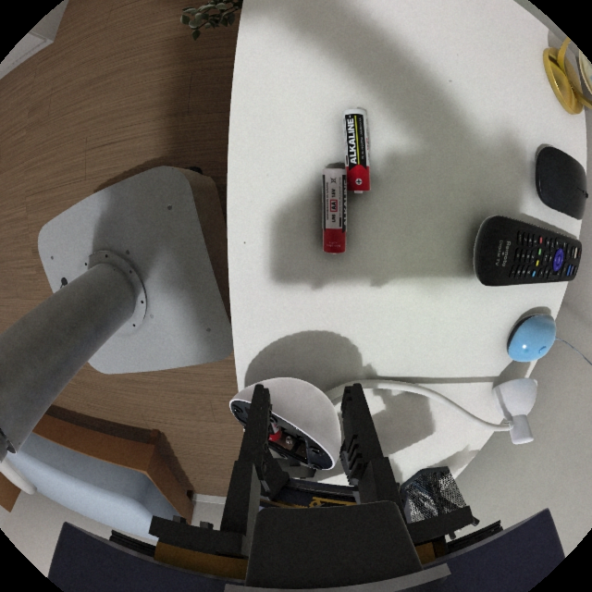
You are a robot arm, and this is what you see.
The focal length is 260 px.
Q1. Forward distance along the gripper's pointing direction, fingertips to the black flat mouse at pixel (554, 183)?
A1. 9 centimetres

Q2. What forward distance along the gripper's axis separates the fingertips from the black remote control?
A2. 7 centimetres

Q3. Is the light blue mouse at pixel (530, 340) within a radius of 12 centimetres around the gripper fingertips? Reply YES or NO.
A3. NO

Q4. How far is the black flat mouse at pixel (554, 183) displaced vertically from the end effector's aim, in the end effector frame?
A4. up by 11 centimetres

Q5. What is the two-direction offset between the gripper axis and the dark mesh pen holder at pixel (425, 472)?
A5. right by 19 centimetres, then down by 28 centimetres

Q6. how much the gripper must go left-right, up-down and front-back for touching the point at (400, 76)?
A6. right by 6 centimetres, then up by 16 centimetres, then forward by 10 centimetres

